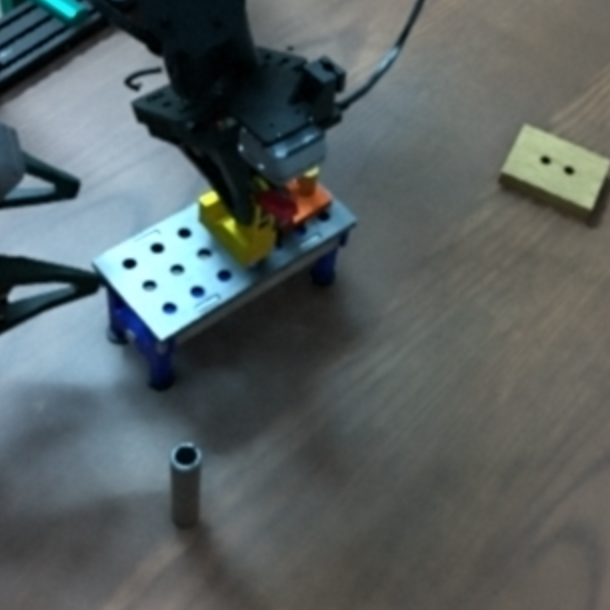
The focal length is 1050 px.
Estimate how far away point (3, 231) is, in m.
0.860
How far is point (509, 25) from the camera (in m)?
1.122
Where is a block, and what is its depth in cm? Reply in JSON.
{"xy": [551, 165], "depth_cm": 98.9}
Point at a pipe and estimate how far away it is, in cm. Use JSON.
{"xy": [183, 485], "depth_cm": 68.2}
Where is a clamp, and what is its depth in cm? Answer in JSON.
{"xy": [225, 231], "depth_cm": 74.9}
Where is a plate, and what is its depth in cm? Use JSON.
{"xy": [151, 275], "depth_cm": 75.6}
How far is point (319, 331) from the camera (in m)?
0.860
